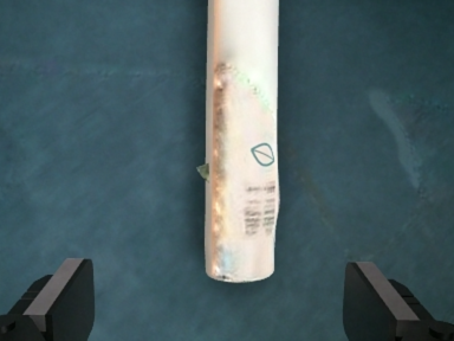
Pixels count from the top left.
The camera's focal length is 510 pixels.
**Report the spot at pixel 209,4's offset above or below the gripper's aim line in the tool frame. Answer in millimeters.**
For the arm to point straight at the spot at pixel 209,4, its up/down shift in the end effector's frame is 96 mm up.

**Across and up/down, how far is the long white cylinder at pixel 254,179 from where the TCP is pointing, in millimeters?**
Shift 19 mm to the right and 9 mm up.

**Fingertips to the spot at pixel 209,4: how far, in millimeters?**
That's about 165 mm.

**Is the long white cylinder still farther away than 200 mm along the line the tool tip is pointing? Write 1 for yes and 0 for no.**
0

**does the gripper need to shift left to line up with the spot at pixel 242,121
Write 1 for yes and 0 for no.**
0

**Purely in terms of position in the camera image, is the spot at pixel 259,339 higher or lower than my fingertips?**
In the camera image, the spot at pixel 259,339 appears lower than the fingertips.

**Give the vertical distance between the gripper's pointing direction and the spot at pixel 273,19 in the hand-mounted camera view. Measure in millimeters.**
Around 88 mm up, I think.

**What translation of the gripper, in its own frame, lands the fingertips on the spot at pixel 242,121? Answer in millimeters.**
In the gripper's own frame, the offset from the fingertips to the spot at pixel 242,121 is 13 mm to the right, 38 mm up and 113 mm forward.

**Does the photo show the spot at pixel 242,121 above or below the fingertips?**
In the photo, the spot at pixel 242,121 is above the fingertips.

